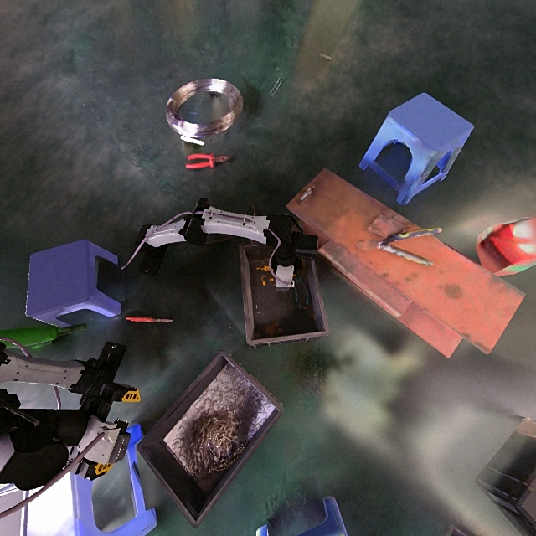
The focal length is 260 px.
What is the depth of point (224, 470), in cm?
73.7
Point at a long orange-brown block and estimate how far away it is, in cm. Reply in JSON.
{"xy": [455, 279], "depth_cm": 73.3}
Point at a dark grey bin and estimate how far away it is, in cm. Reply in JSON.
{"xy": [183, 487], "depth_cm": 68.2}
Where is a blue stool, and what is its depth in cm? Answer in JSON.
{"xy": [52, 284], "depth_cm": 82.0}
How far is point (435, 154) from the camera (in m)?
0.86
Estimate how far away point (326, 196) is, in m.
0.87
